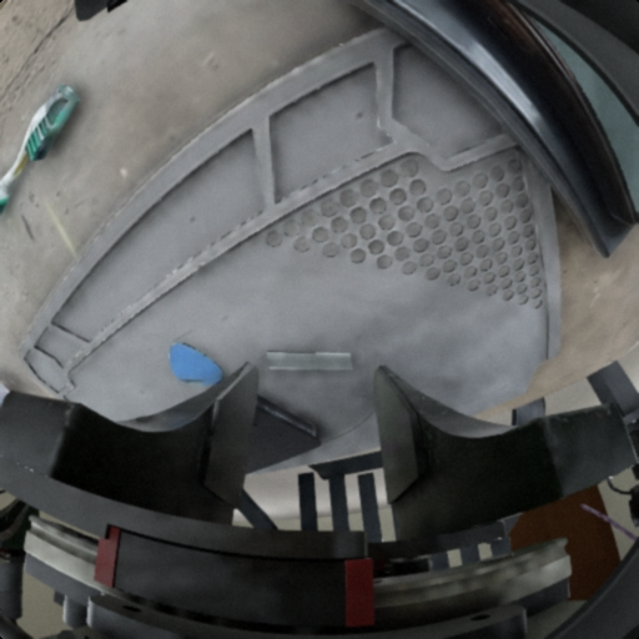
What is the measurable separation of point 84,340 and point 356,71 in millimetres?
190

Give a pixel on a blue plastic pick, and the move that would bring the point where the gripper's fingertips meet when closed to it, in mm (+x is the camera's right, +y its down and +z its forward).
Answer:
(182, 358), offset (-70, 1, 11)

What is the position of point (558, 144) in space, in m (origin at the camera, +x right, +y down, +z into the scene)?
(0.079, -0.058, 0.070)

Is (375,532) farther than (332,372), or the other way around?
(375,532)

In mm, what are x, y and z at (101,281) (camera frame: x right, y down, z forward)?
(-105, -18, 124)

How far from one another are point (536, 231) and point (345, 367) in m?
0.111

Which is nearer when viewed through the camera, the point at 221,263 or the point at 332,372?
the point at 221,263

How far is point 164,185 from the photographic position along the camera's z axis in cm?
9.6

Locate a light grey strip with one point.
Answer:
(273, 362)

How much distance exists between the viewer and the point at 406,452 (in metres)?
0.089

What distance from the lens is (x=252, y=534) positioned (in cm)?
2.5

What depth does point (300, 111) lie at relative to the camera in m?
0.084

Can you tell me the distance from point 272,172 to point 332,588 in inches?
4.19

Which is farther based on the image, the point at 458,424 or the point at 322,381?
the point at 322,381

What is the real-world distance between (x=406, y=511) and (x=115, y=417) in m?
0.226

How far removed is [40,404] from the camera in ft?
0.105

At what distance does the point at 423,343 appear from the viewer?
0.488 ft

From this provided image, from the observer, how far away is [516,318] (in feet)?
0.454

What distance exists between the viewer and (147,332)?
145 millimetres
